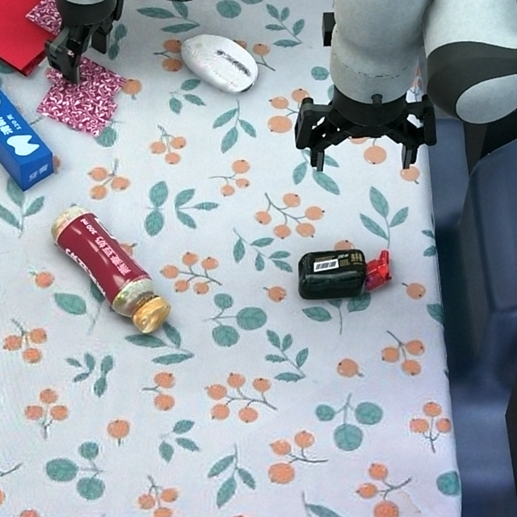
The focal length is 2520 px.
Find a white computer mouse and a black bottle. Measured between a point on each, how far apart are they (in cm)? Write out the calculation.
White computer mouse: at (242, 72), depth ≈ 312.6 cm
Black bottle: at (314, 278), depth ≈ 294.2 cm
Offset across the image ≈ 26.5 cm
Depth offset = 312.6 - 294.2 = 18.4 cm
Distance = √(offset across the image² + depth offset²) = √(26.5² + 18.4²) = 32.3 cm
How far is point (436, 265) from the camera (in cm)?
299.6
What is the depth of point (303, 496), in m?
2.825
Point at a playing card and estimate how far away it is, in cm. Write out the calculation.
Location: (79, 108)
Opposite edges: (46, 95), (108, 121)
Span in pixels = √((108 - 46)² + (121 - 95)²) = 67 px
True span ≈ 8.6 cm
Distance = focal length × true span / span in pixels = 2520 × 8.6 / 67 = 323.5 cm
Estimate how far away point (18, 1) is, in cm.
319.1
